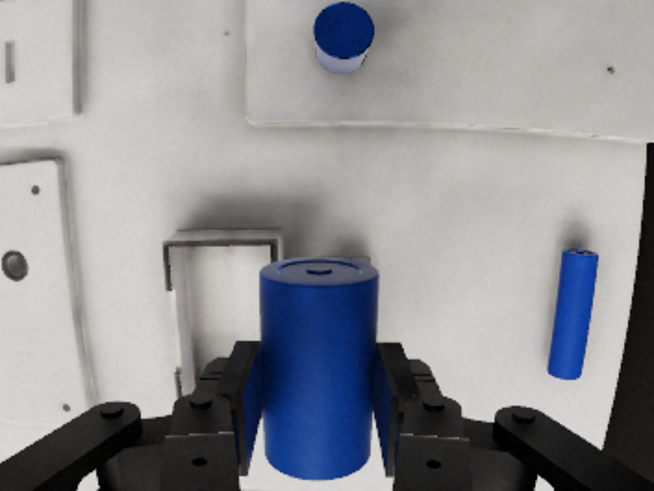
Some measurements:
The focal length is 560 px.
<question>distance from camera to point column 440, row 208, in inches? Answer in a sentence.</question>
<answer>Point column 440, row 208 sits about 7.9 in away.</answer>
<question>distance from camera to the large blue cylinder at column 312, row 334, in inches? Answer in a sentence.</question>
<answer>The large blue cylinder at column 312, row 334 sits about 5.5 in away.</answer>
<question>distance from camera to the thin blue cylinder at column 582, row 278, in inches? Answer in a sentence.</question>
<answer>The thin blue cylinder at column 582, row 278 sits about 7.5 in away.</answer>
<question>distance from camera to the blue short cylinder at column 349, row 26, in inches? Answer in a sentence.</question>
<answer>The blue short cylinder at column 349, row 26 sits about 5.6 in away.</answer>
<question>distance from camera to point column 184, row 477, in inches? Answer in a sentence.</question>
<answer>Point column 184, row 477 sits about 3.0 in away.</answer>
<question>distance from camera to point column 236, row 67, in inches? Answer in a sentence.</question>
<answer>Point column 236, row 67 sits about 7.5 in away.</answer>
